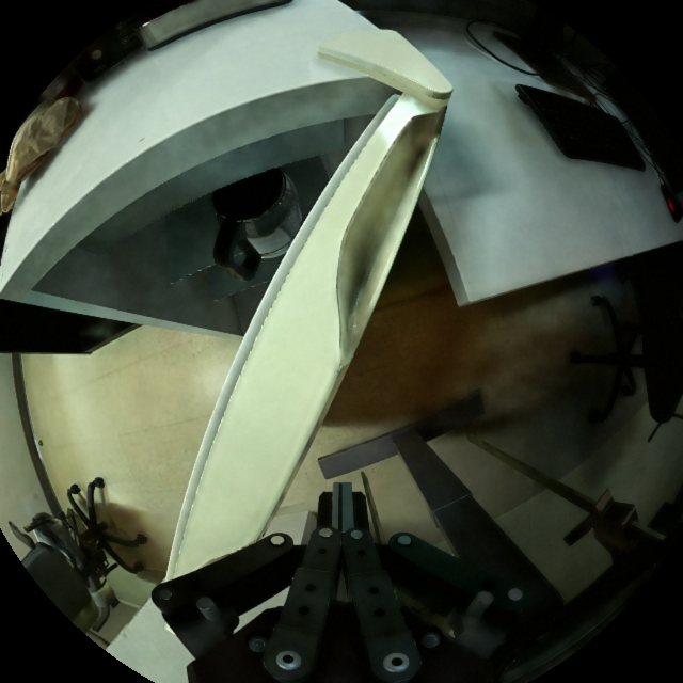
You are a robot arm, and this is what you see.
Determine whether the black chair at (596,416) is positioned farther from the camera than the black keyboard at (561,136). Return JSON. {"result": true}
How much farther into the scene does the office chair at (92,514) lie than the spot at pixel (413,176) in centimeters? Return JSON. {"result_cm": 63.2}
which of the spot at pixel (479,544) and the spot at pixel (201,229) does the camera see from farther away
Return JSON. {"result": "spot at pixel (201,229)"}
